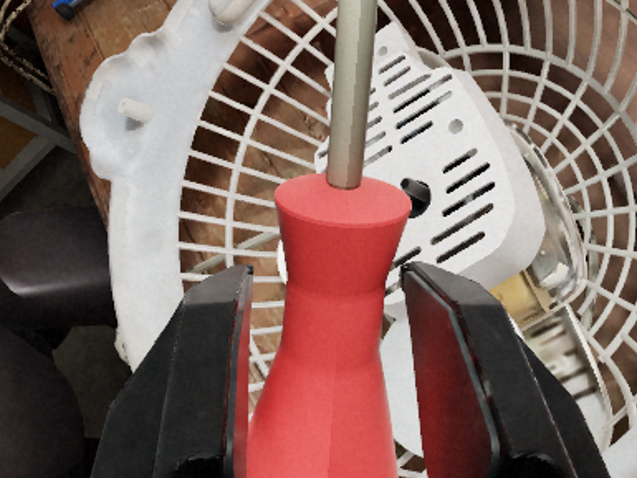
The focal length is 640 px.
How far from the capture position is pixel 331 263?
0.086 m

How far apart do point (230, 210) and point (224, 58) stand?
0.228ft

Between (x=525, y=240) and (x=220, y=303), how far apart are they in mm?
153

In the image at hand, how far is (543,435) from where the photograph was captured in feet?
0.197

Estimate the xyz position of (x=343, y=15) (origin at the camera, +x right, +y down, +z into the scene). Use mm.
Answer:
(3, -28, 77)

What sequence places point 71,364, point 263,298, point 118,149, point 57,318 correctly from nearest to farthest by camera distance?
1. point 118,149
2. point 263,298
3. point 57,318
4. point 71,364

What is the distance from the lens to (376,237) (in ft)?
0.276

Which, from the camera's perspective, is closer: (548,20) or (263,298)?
(548,20)

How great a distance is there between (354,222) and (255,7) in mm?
207

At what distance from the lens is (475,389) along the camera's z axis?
0.067m

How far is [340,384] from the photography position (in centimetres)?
9.5

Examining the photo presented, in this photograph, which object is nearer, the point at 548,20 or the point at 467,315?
the point at 467,315

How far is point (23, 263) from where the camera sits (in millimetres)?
423

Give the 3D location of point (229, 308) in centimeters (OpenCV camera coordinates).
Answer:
(-1.1, 0.9, 7.7)

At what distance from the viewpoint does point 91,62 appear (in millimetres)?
436

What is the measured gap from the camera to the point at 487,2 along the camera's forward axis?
1.048 ft

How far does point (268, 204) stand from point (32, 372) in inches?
8.29

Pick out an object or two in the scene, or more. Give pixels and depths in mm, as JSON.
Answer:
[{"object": "white vented motor cover", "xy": [510, 220], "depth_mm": 199}, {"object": "red screwdriver", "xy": [331, 283], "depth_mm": 87}]
